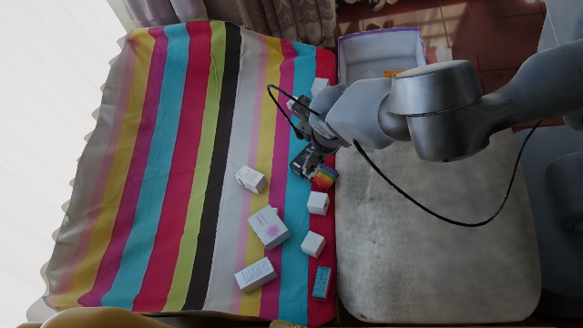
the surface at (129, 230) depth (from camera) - 1288 mm
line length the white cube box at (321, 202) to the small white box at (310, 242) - 102 mm
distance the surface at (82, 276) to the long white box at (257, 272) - 401 mm
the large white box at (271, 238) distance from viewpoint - 1186 mm
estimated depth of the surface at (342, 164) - 1277 mm
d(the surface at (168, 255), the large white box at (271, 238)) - 272 mm
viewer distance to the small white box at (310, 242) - 1176 mm
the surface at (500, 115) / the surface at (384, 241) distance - 580 mm
